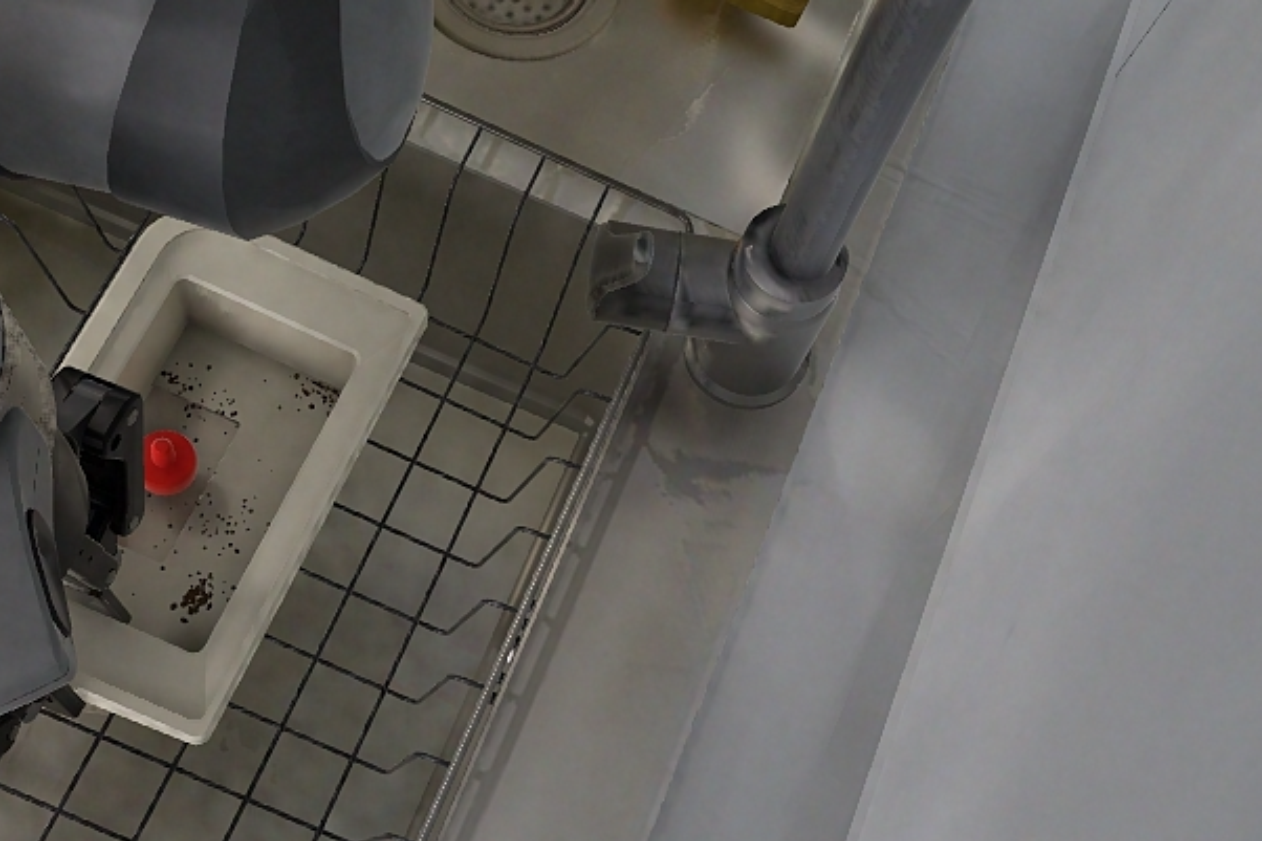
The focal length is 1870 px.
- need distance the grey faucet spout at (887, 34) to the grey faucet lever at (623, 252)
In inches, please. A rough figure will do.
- 6 inches
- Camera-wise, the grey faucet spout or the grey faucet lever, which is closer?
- the grey faucet spout
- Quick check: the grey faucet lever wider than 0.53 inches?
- yes
